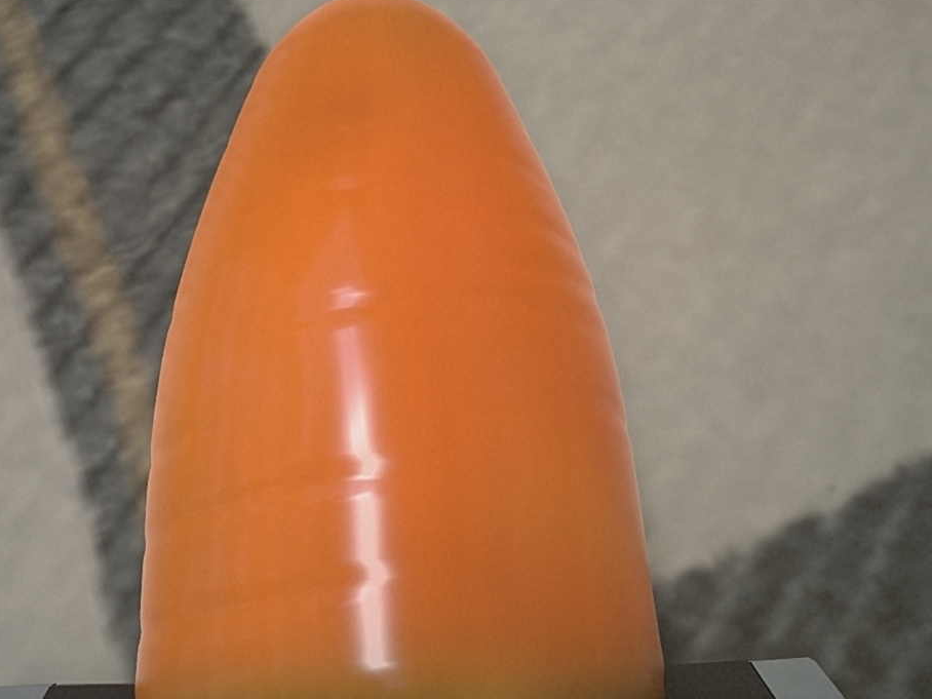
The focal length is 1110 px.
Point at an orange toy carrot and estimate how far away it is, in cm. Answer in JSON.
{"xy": [373, 499], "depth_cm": 6.9}
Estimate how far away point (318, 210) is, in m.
0.079
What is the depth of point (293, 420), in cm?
7.2
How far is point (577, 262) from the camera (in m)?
0.086
